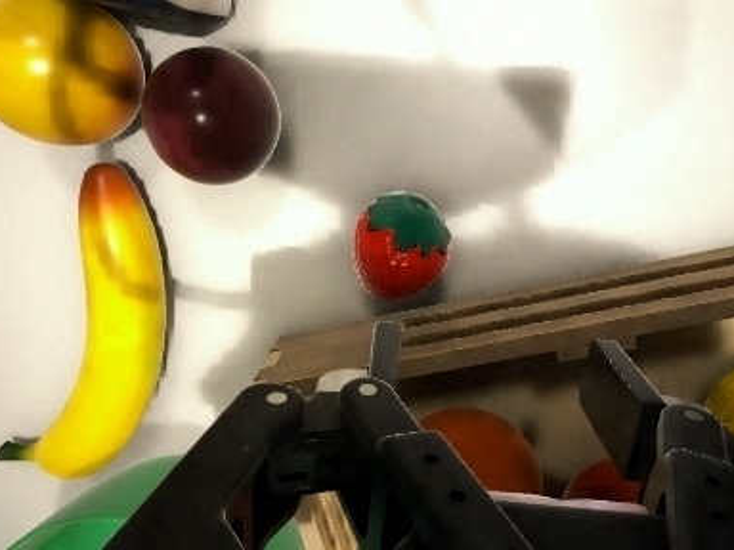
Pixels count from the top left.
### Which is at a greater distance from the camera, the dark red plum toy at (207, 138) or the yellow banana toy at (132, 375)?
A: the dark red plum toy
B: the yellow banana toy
B

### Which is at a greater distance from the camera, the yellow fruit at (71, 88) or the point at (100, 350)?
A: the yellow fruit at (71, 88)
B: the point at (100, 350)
B

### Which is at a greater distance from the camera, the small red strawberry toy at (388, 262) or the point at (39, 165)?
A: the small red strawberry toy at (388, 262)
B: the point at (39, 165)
B

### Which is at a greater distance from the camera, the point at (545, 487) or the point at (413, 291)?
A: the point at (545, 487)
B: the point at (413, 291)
A

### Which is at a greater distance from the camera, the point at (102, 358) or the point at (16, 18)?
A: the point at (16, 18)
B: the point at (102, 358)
B

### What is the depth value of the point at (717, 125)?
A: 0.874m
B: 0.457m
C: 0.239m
C

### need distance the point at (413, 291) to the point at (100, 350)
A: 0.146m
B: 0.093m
A

